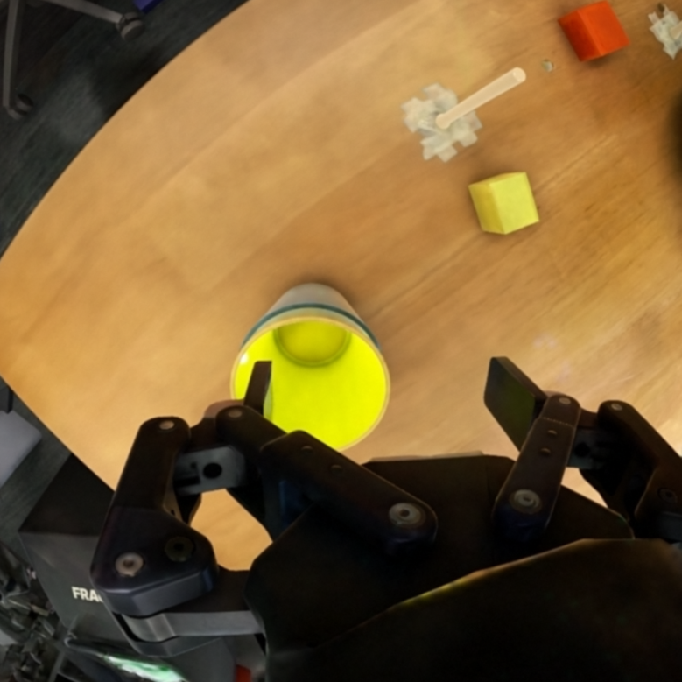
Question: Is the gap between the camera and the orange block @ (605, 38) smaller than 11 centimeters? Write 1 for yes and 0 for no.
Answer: 0

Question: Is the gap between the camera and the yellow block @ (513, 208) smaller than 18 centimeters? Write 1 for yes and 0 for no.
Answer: 0

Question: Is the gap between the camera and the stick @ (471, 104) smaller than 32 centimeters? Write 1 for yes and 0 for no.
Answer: 1

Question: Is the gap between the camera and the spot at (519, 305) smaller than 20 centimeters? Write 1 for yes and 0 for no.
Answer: 0

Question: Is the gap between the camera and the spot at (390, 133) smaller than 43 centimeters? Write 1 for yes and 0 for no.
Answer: 1

